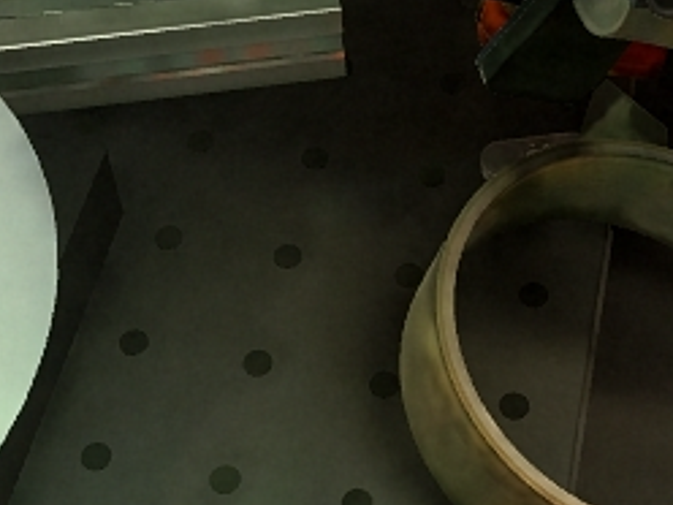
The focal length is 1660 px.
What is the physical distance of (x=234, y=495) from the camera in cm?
31.1

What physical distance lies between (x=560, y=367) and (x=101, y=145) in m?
0.110

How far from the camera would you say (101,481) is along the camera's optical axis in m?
0.314

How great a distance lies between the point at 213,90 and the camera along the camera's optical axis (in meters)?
0.362

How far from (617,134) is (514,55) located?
55 millimetres

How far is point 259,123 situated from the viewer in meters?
0.359

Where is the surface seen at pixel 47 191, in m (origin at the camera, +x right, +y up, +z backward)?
(-0.053, 0.011, -0.305)

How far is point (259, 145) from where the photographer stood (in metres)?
0.356

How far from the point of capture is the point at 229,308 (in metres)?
0.333

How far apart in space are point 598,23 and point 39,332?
0.109 meters

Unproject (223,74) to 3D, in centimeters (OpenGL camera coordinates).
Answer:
(-2.4, 3.8, -35.7)

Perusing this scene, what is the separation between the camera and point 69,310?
1.006 ft

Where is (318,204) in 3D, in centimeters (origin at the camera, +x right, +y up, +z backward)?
(-0.4, 1.0, -34.6)

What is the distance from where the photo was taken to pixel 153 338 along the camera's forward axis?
1.084 feet

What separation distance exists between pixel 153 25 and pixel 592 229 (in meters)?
0.100

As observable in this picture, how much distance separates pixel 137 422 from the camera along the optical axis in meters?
0.320
